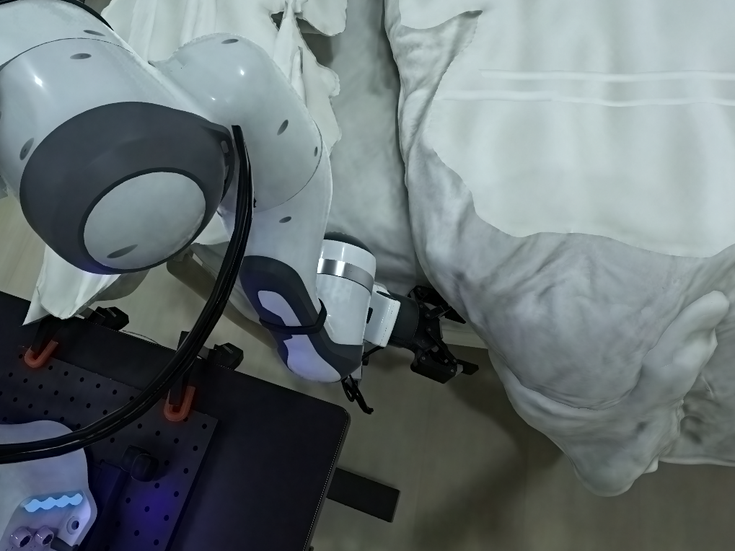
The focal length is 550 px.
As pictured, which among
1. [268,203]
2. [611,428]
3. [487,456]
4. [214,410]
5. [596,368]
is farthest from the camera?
[487,456]

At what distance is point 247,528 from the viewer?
0.58 meters

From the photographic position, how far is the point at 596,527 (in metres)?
1.19

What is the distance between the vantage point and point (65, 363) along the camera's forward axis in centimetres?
68.5

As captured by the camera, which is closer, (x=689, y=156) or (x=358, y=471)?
(x=689, y=156)

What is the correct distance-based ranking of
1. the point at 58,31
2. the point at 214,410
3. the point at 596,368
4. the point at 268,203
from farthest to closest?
the point at 596,368, the point at 214,410, the point at 268,203, the point at 58,31

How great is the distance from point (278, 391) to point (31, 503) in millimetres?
259

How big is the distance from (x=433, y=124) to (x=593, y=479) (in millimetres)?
601

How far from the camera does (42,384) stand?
0.68 metres

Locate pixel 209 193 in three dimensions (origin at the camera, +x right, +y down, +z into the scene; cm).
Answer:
(-9.0, -4.7, 30.7)

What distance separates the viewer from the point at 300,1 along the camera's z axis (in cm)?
74.3

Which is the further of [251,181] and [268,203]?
[268,203]

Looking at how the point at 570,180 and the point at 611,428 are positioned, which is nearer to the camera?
the point at 570,180

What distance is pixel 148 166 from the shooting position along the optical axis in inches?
10.52

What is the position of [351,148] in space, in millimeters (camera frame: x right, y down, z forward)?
(-25, -199, 850)

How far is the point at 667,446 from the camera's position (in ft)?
2.88

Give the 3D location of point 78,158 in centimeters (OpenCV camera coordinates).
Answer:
(-13.8, -5.6, 25.5)

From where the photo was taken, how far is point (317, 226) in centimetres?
47.8

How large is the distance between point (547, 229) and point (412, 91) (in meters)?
0.32

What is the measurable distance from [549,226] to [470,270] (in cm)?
10.6

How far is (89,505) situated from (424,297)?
533mm

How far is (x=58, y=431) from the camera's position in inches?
23.51

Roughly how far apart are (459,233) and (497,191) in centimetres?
6.9
